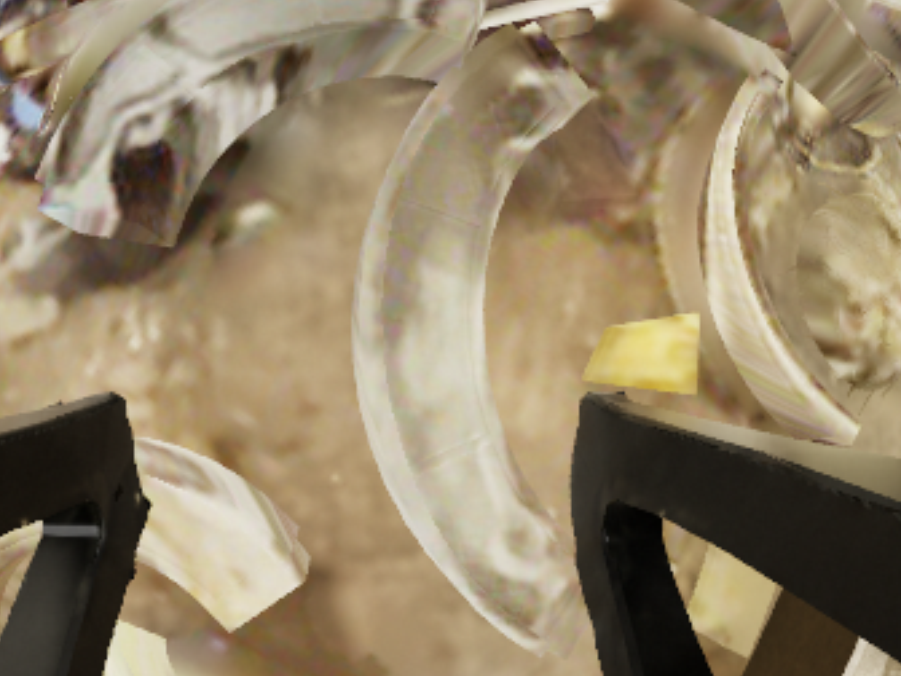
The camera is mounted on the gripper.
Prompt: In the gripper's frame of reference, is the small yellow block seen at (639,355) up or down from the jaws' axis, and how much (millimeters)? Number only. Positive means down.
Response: 24

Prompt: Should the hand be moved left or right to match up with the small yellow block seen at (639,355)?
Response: right

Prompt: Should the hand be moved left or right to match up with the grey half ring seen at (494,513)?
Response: right

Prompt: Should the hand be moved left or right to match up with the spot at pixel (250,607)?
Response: left

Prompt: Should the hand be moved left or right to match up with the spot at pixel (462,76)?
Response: right

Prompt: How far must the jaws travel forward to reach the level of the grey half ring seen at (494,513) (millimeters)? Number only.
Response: 47

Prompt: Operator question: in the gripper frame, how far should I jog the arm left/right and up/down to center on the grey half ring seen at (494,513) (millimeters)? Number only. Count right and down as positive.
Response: [30, 47]

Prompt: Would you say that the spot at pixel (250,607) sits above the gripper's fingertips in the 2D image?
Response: no

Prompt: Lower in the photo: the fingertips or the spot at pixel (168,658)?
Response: the spot at pixel (168,658)

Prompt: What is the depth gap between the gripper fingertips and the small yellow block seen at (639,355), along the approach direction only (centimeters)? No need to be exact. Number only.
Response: 8

